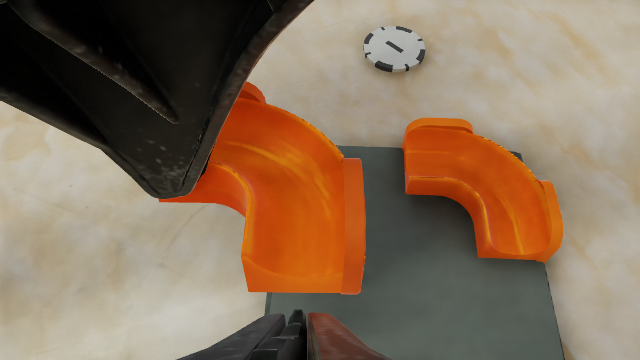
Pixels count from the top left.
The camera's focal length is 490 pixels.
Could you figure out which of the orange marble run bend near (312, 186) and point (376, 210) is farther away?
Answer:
point (376, 210)
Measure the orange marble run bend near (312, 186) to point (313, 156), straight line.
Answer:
~1.0 centimeters
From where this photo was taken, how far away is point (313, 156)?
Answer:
~15.6 centimeters
